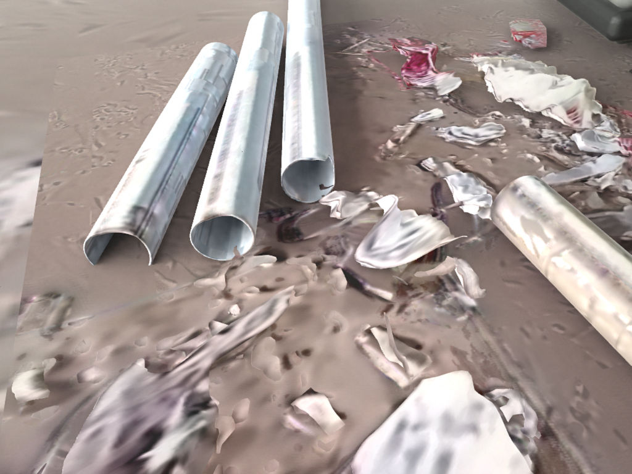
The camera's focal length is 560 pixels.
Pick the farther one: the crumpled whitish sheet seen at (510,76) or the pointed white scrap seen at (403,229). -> The crumpled whitish sheet
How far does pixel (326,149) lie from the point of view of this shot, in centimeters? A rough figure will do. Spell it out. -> Ninety-two centimetres
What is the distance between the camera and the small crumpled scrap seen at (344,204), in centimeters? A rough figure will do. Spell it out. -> Ninety-one centimetres
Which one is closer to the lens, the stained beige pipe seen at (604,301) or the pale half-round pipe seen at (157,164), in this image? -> The stained beige pipe
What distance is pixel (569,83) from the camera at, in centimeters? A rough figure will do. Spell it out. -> One hundred thirteen centimetres
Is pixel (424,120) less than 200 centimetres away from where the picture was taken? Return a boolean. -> True
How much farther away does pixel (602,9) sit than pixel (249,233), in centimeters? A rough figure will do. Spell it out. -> Forty-four centimetres
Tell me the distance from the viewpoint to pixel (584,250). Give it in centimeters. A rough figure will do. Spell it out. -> Seventy centimetres
